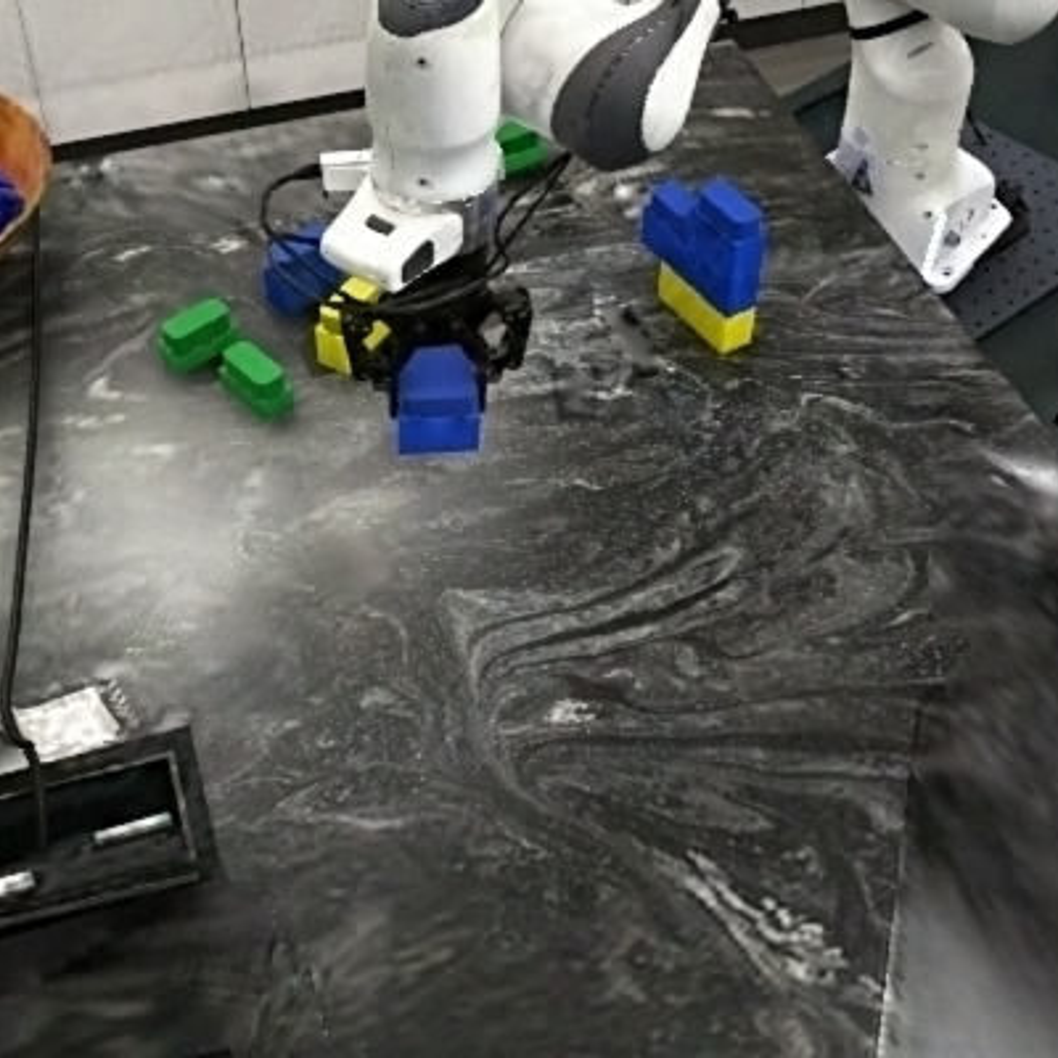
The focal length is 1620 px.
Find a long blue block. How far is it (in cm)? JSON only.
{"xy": [673, 249], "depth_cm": 138.9}
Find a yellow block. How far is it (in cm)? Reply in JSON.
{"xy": [726, 329], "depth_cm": 136.4}
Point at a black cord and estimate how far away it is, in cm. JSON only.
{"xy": [25, 519], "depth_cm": 124.5}
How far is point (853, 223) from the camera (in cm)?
150.4
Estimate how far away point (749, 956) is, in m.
1.000
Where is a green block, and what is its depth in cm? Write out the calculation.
Pixel: (181, 339)
Endpoints: (161, 354), (229, 317)
Apparent size = √((229 − 161)² + (354 − 317)²) = 77 px
Physical size ≈ 6.7 cm
Depth = focal length × physical size / apparent size = 1620 × 6.7 / 77 = 141.0 cm
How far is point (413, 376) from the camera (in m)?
1.236
